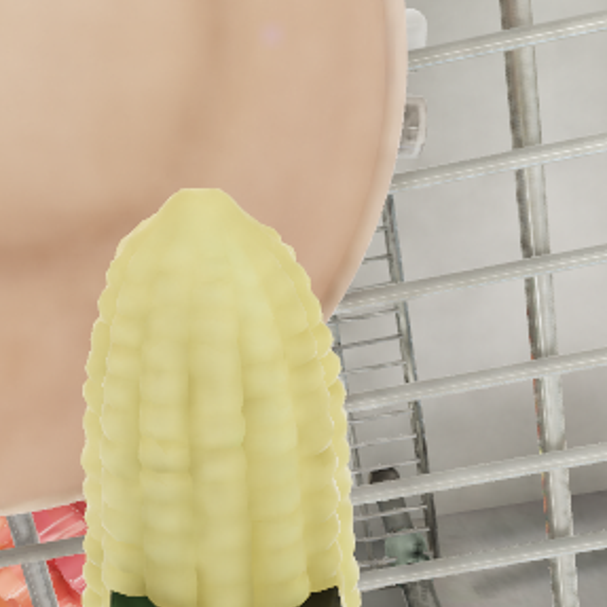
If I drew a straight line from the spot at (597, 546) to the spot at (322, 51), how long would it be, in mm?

121 mm

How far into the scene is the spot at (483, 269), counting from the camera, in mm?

226 mm

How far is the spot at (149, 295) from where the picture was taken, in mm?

127 mm

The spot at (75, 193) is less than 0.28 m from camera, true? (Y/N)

Y

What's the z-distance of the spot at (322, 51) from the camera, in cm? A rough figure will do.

18 cm

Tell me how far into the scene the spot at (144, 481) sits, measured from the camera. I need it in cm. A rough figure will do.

13 cm

